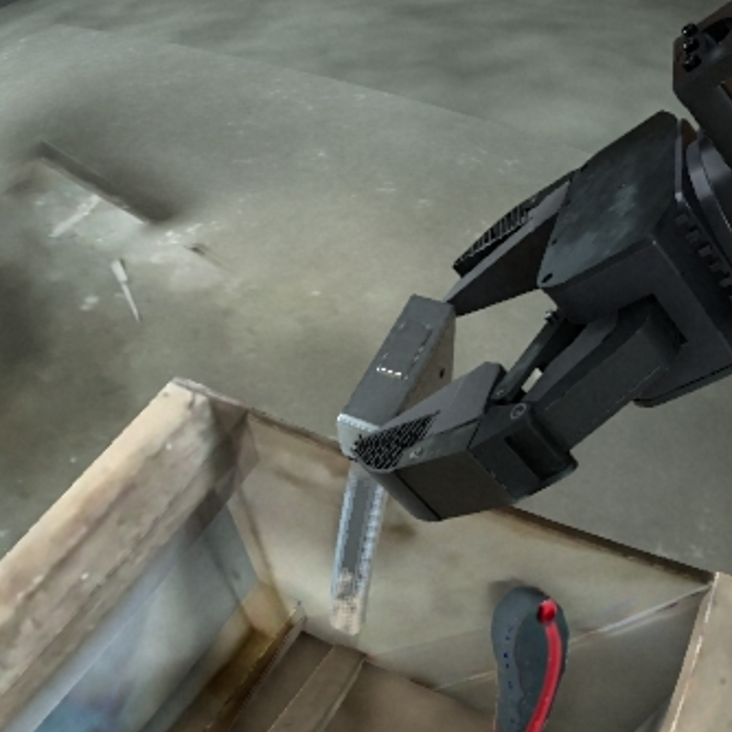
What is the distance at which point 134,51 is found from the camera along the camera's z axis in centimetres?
159.6

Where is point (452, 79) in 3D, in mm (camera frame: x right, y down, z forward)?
(193, -577, 1333)

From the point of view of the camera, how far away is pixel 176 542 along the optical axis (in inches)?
12.56

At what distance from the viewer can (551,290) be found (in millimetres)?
191

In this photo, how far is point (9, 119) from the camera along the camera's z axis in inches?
53.70

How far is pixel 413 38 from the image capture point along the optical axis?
1.51m

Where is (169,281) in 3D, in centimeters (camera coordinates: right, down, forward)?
(-26.9, -11.5, 91.7)

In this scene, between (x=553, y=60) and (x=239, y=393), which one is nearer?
(x=239, y=393)

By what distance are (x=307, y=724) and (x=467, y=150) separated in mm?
954

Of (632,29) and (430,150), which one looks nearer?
(430,150)

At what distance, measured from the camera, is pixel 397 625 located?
0.45 meters

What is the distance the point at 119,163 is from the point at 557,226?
1.12 metres

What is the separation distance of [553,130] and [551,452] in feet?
3.65

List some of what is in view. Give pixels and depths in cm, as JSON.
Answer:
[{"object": "red handled pruning saw", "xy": [527, 634], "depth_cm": 31.2}]

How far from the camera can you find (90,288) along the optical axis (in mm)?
915

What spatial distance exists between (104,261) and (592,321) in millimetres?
898

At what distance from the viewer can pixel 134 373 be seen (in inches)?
31.42

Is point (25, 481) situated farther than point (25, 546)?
Yes
